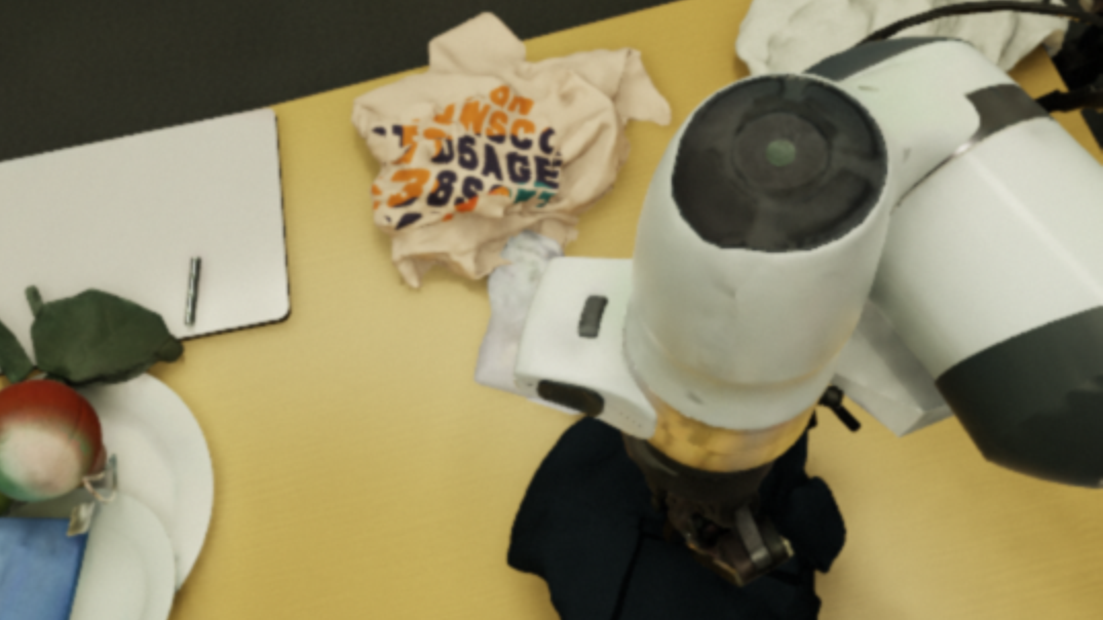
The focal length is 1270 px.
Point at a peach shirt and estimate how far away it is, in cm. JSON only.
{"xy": [448, 159], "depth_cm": 92.2}
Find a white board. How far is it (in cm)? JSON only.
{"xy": [155, 216], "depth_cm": 103.2}
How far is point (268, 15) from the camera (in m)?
2.091
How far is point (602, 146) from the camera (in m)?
0.962
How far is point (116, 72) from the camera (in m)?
2.084
